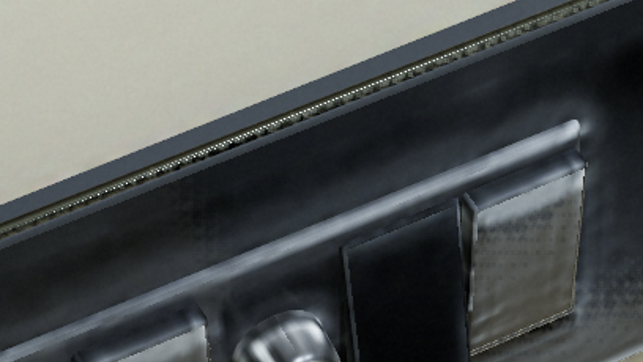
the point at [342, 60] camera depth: 42.3 cm.
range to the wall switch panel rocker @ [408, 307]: 45.3 cm.
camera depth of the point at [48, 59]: 39.1 cm.
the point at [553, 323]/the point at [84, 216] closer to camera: The point at [84, 216].
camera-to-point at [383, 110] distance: 42.3 cm.
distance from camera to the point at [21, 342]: 41.9 cm.
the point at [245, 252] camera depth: 43.0 cm.
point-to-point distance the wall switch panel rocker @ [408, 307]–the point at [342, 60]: 5.3 cm.
